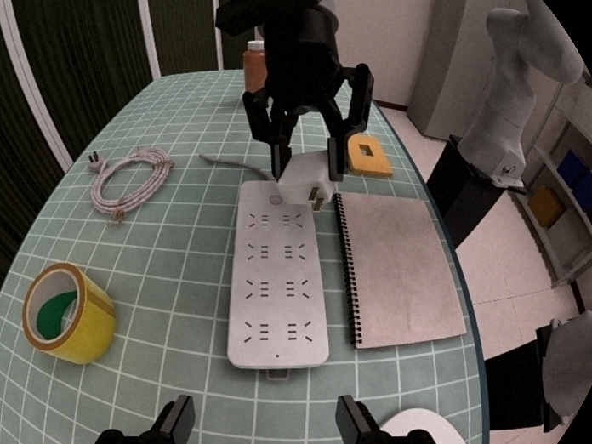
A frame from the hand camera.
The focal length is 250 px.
**Question:** What's the fingertip-to-target distance if the target is the yellow sponge block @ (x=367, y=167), in m?
**Answer:** 0.361

**Question:** How much left-right adjustment before the fingers are lined up with the white plug, in m? Use signs: + is right.
**Answer:** 0.031

**Question:** Does point (x=165, y=399) sit on the left-hand side of the gripper in this picture?
**Answer:** Yes.

**Question:** How far to go forward till I'm level with the power strip @ (x=289, y=302), in m?
**Answer:** 0.098

**Question:** Along the tool's pointing axis, how far past the tip is the yellow tape roll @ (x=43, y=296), in m?
**Answer:** 0.071

**Question:** Distance between end-effector fingertips and the coiled cable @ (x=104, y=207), in m?
**Answer:** 0.341

